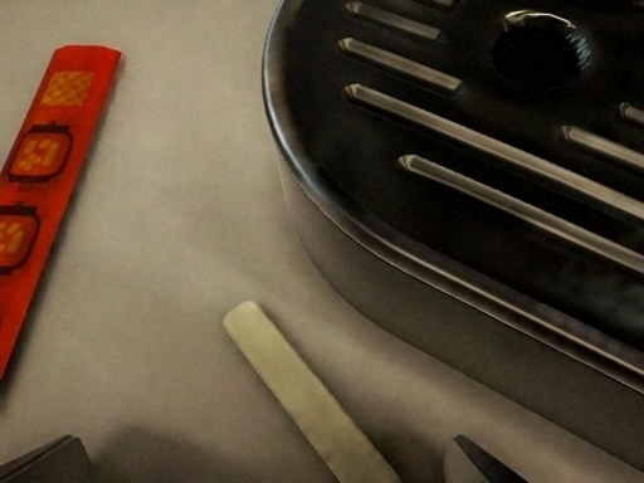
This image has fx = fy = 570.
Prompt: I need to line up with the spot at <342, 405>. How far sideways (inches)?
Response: right: 0.6 inches

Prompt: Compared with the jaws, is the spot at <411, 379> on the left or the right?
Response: right

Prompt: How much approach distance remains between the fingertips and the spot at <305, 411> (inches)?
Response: 0.3 inches

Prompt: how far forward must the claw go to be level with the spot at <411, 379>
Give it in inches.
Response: 0.7 inches

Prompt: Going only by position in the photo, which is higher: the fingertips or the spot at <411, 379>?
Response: the spot at <411, 379>

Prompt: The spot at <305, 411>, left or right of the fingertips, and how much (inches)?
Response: right: 0.3 inches

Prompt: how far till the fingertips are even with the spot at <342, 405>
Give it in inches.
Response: 0.5 inches

